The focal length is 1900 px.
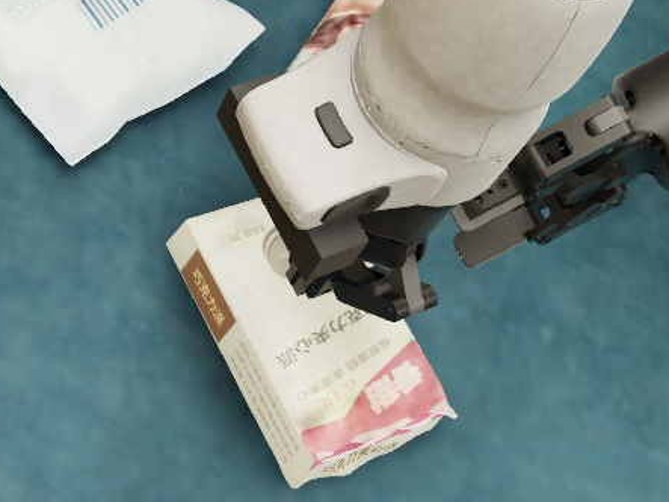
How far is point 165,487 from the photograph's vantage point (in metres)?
1.03

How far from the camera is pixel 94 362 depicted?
3.438 feet

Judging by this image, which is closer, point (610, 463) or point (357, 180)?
point (357, 180)

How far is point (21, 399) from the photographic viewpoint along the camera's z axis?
3.338ft

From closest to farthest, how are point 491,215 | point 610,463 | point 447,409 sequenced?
point 491,215
point 447,409
point 610,463

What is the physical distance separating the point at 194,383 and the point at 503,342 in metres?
0.22

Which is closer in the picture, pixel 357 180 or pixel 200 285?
pixel 357 180

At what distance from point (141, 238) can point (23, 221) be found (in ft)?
0.23

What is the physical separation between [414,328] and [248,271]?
0.13 meters

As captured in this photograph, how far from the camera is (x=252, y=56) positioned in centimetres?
120.5

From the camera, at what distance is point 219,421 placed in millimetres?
1065

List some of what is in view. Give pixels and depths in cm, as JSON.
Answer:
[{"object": "white plastic packet", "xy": [101, 29], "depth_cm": 112.6}]

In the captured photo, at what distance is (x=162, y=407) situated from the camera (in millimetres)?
1053

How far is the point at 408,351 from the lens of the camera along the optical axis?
110.4 centimetres

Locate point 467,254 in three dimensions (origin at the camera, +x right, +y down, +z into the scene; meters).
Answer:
(0.077, 0.002, 1.108)

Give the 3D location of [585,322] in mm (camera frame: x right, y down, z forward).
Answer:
(160, 46, 1219)

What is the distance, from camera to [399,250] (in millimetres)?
909

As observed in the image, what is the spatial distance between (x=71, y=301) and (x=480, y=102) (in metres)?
0.36
